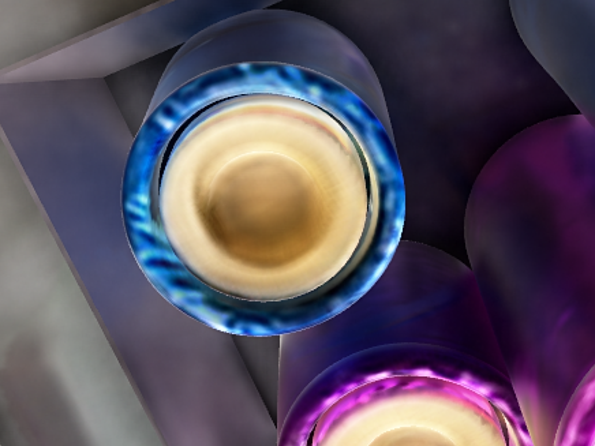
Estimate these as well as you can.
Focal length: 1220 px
depth to the short blue candle at pixel (223,231) (inches):
8.8
closest to lens, the surface at (161,366) or the surface at (567,255):
surface at (567,255)
the short blue candle at pixel (223,231) distance from the surface at (161,366) (inches):
2.0
